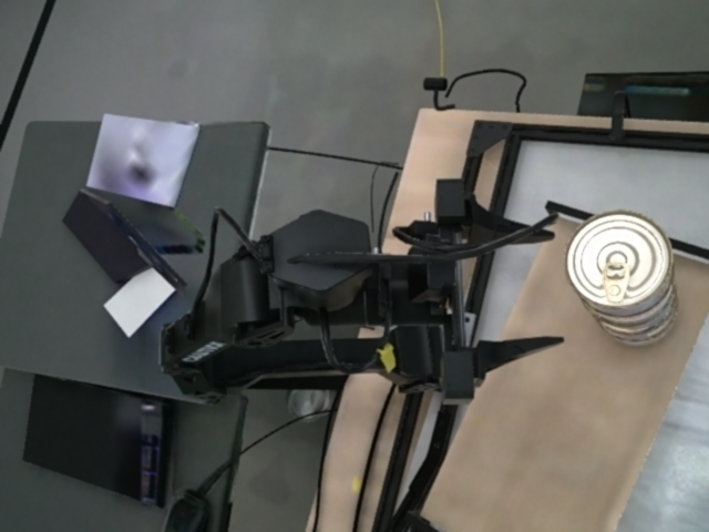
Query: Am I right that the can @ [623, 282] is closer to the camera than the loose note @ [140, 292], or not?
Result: yes
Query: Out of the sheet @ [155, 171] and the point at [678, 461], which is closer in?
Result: the point at [678, 461]
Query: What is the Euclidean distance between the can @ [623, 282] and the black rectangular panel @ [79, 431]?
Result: about 969 mm
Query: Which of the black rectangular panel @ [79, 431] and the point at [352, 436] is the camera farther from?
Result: the black rectangular panel @ [79, 431]
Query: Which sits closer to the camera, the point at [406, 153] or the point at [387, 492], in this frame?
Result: the point at [387, 492]
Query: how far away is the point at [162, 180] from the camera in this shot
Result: about 1122 mm
